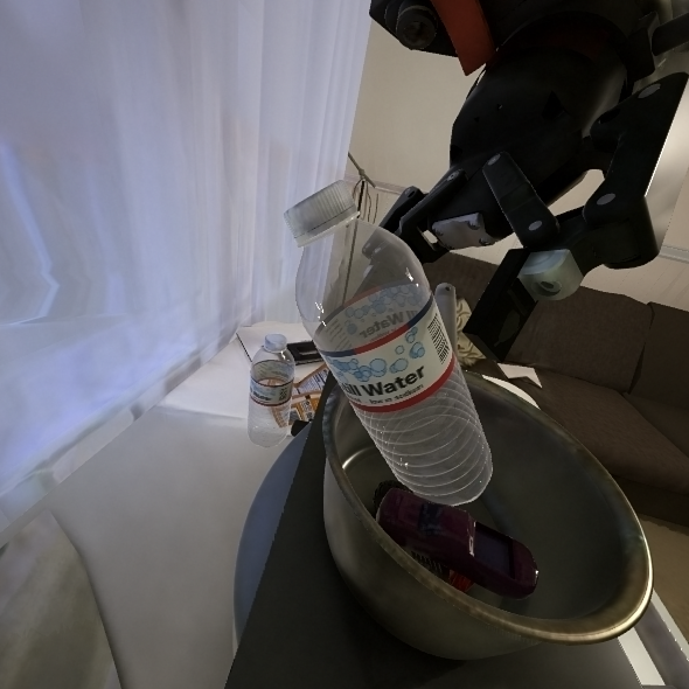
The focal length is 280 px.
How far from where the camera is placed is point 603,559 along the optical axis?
0.409 ft

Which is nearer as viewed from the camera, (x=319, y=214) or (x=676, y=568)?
(x=319, y=214)

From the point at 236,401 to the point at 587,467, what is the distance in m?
0.511

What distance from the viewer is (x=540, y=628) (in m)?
0.084

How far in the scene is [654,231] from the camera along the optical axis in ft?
0.285

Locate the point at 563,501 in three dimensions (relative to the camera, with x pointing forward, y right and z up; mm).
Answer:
(163, 127, -91)

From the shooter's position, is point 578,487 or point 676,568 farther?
point 676,568

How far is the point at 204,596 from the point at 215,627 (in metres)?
0.030

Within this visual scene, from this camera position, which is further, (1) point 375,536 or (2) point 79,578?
(2) point 79,578

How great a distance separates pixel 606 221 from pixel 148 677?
1.418ft

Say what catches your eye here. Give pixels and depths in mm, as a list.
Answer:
- clear water bottle (338, 282): 109 mm
- toy truck (447, 537): 132 mm

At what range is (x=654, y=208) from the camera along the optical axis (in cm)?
8.5

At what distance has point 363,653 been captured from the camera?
0.130 m

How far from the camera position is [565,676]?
5.40 inches

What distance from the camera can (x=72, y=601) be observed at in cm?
25.6

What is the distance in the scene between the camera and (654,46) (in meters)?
0.120

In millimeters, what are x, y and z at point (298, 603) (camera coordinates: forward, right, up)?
(141, -23, -130)

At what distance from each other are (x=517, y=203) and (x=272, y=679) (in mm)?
221
